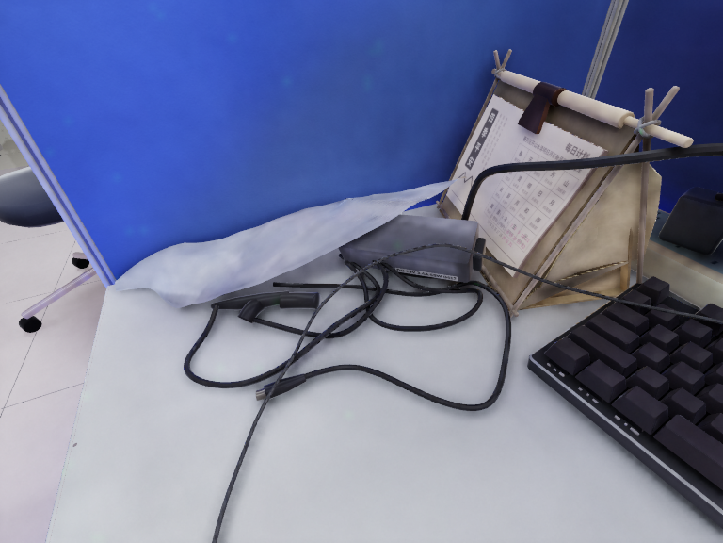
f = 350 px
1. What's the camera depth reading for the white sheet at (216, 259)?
Around 13.4 inches.
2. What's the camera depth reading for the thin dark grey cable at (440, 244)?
Around 10.5 inches.
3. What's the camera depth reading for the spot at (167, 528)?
Around 7.5 inches.
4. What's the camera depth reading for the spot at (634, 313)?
Around 9.8 inches.
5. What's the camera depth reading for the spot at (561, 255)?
Around 10.7 inches.
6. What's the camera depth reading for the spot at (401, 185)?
Around 16.8 inches.
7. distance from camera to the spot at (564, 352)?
Depth: 9.1 inches.
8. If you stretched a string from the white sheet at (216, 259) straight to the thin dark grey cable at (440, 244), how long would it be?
That's roughly 8.4 inches.
